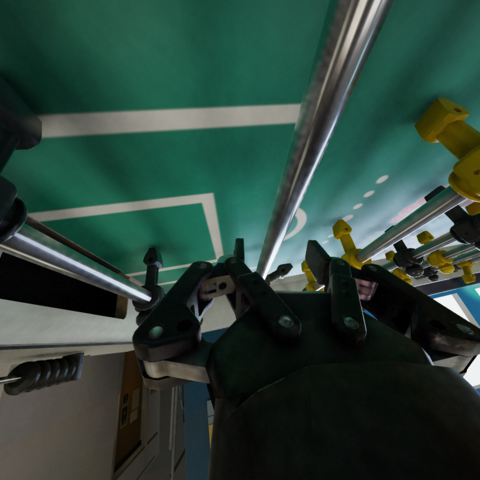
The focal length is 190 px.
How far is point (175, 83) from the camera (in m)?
0.118
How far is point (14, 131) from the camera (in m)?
0.098
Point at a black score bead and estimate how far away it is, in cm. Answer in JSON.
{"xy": [27, 373], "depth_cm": 21.0}
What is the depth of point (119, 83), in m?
0.112
